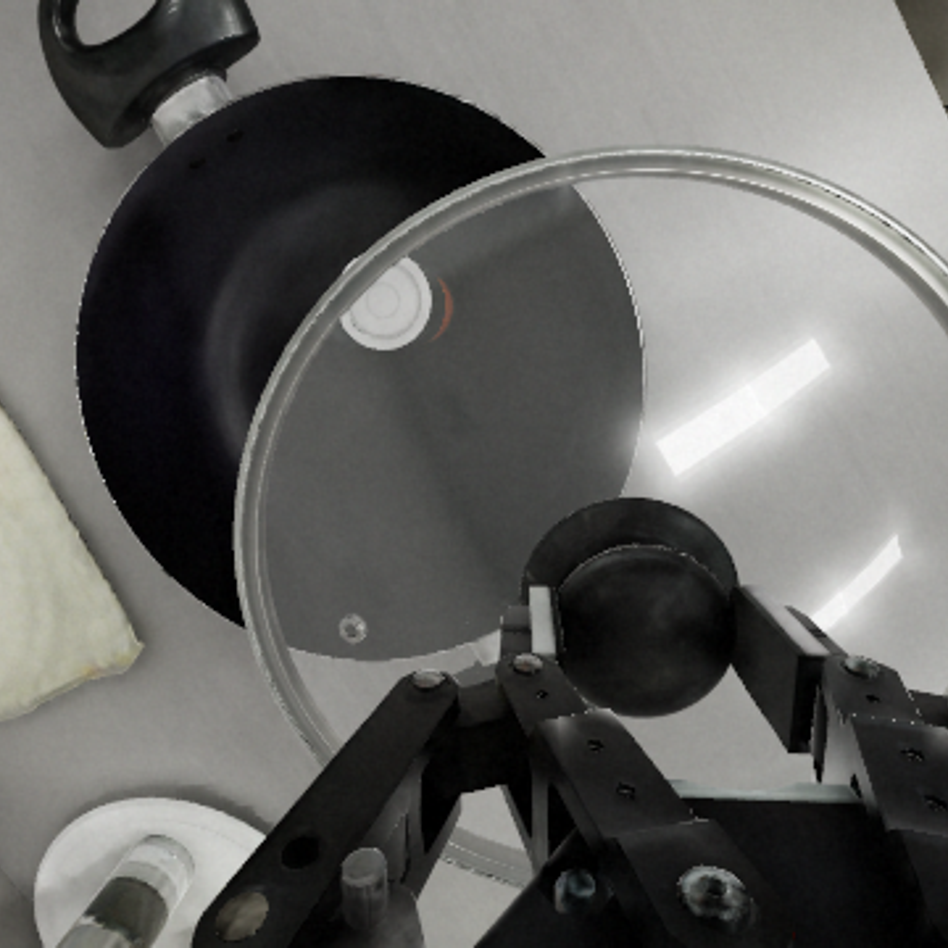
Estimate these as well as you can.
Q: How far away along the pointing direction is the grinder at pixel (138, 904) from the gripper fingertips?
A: Along the tool axis, the grinder at pixel (138, 904) sits beyond the tool tip by 15.7 centimetres.
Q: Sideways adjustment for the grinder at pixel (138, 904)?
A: The lateral offset of the grinder at pixel (138, 904) from the gripper fingertips is 26.9 centimetres left.
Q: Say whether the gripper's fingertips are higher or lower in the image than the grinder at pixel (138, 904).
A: In the image, the gripper's fingertips appear higher than the grinder at pixel (138, 904).
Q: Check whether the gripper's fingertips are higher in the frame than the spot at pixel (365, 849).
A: Yes.
